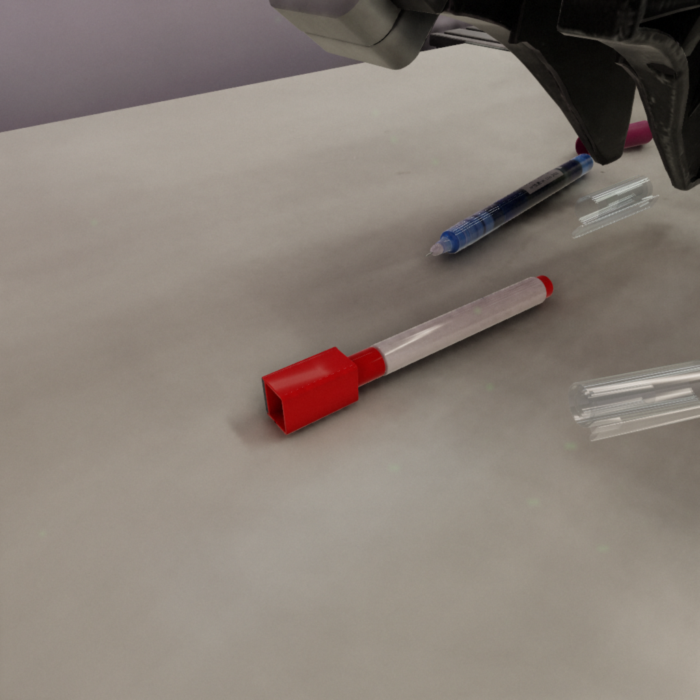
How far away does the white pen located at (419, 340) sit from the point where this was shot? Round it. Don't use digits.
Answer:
Eighteen centimetres
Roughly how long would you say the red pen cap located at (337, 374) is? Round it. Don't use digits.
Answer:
Four centimetres
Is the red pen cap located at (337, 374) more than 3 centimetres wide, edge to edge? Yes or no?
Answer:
No
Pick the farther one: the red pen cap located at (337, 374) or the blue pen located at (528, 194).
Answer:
The blue pen
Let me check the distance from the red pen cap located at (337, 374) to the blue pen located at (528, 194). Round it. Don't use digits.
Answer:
Fifteen centimetres
